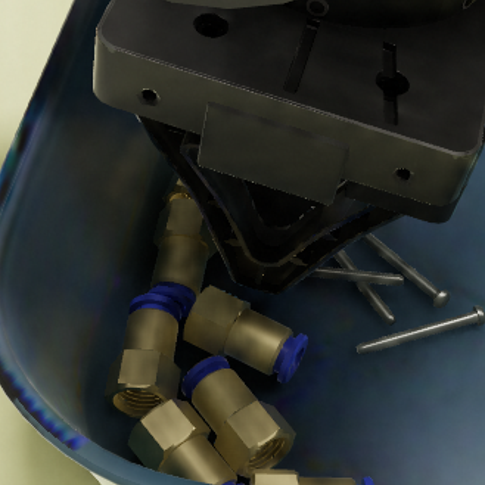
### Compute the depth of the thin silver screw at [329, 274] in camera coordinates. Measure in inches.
About 11.5 in.

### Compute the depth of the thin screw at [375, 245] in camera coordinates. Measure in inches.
About 11.7 in.

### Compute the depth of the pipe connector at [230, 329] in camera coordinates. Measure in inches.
About 10.7 in.

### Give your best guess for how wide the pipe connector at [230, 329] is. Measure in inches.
About 0.5 in.

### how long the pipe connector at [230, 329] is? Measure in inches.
About 1.1 in.

